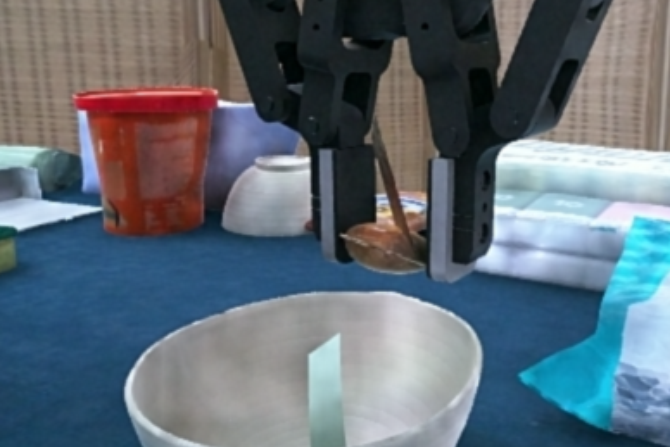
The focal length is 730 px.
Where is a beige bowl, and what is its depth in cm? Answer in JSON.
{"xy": [411, 359], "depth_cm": 29.4}
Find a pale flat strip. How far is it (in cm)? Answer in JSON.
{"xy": [330, 406], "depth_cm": 25.7}
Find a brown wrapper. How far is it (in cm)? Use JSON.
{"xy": [401, 259], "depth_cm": 22.0}
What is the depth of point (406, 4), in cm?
20.0
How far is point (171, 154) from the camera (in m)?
0.614
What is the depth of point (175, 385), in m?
0.267
